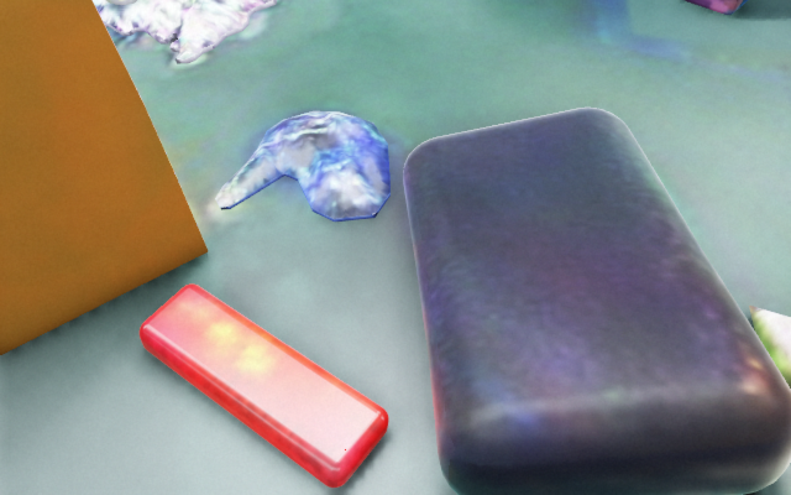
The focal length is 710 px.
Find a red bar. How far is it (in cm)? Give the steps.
Location: (266, 387)
Endpoints: (235, 417), (288, 345)
Apparent size = √((288 - 235)² + (417 - 345)²) = 89 px
True size ≈ 2.5 cm
Distance from the camera = focal length × true size / apparent size = 710 × 2.5 / 89 = 19.9 cm
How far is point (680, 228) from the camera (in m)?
0.195
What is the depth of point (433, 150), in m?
0.235
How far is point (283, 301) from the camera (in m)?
0.229
